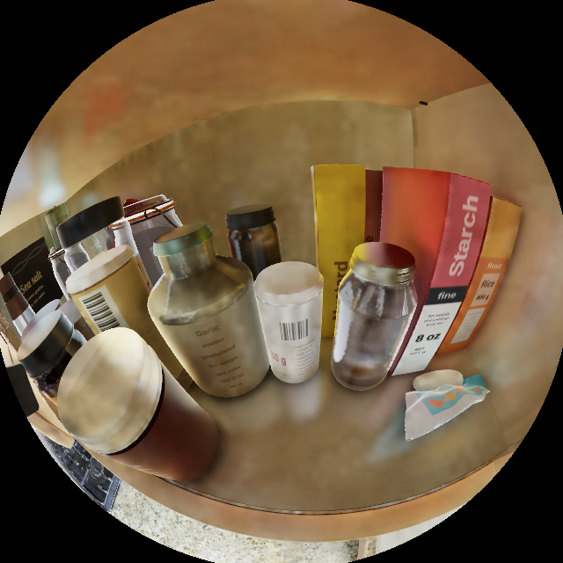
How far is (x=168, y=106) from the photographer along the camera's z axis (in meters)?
0.116

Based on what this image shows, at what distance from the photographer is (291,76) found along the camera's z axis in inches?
4.14

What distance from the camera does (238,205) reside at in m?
0.253

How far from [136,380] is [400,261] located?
118 mm

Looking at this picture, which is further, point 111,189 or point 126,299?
point 111,189

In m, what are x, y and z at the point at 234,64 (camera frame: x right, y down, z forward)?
(-0.033, -0.153, 0.077)

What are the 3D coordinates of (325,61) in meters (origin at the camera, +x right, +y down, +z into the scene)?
(0.032, -0.162, 0.079)

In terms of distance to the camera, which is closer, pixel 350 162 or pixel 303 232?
pixel 350 162

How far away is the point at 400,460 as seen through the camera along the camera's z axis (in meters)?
0.069

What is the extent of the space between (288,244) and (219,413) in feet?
0.737

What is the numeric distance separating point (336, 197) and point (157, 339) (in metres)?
0.140

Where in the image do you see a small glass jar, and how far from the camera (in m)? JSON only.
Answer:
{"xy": [379, 294], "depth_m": 0.082}

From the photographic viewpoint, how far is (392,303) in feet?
0.264

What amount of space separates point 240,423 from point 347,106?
13.11 inches

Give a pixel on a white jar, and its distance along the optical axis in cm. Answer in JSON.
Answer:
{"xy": [290, 343], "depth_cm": 10.7}

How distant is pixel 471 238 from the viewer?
64 millimetres

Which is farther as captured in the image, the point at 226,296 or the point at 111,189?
the point at 111,189

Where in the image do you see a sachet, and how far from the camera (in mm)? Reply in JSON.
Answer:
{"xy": [450, 395], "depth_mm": 71}

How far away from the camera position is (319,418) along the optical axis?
0.107 m

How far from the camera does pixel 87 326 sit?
116mm
